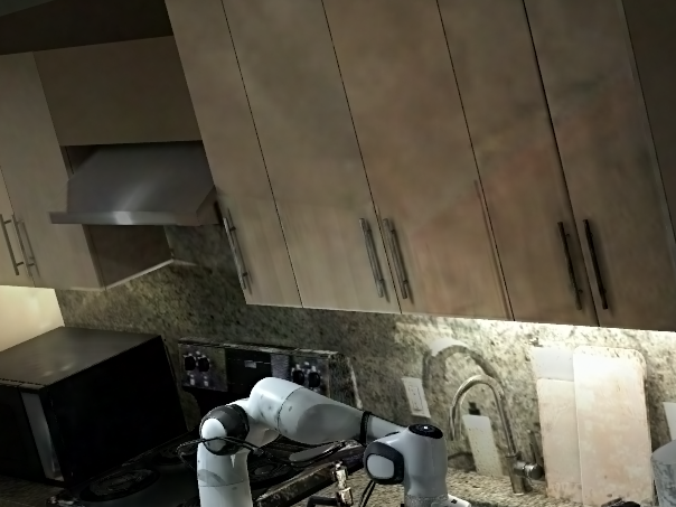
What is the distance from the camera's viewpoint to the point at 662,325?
4.224 meters

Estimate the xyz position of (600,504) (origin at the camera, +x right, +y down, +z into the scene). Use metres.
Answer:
(0.647, 0.618, 4.919)

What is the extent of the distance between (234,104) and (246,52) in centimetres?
17.4

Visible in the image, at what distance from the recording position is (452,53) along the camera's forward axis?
14.566ft

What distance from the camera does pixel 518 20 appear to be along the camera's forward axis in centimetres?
424.5

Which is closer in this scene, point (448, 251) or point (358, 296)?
point (448, 251)

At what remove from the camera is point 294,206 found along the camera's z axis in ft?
16.702

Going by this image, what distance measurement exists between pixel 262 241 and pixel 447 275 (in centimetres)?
71.0

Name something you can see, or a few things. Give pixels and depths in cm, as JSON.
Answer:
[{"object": "cutting board", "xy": [606, 421], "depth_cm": 486.0}, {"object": "wall cupboard door", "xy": [594, 152], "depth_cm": 420.4}]

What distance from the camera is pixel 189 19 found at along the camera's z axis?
516.9cm

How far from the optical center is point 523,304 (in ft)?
14.906

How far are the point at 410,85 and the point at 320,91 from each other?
1.099 ft

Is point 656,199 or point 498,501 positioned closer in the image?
point 656,199

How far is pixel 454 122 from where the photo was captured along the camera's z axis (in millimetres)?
4512

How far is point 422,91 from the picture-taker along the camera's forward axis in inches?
179.59

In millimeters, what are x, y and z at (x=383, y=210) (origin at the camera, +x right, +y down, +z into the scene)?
(110, -103, 4820)

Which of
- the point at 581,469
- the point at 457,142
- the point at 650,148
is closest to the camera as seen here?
the point at 650,148

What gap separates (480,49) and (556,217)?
15.92 inches
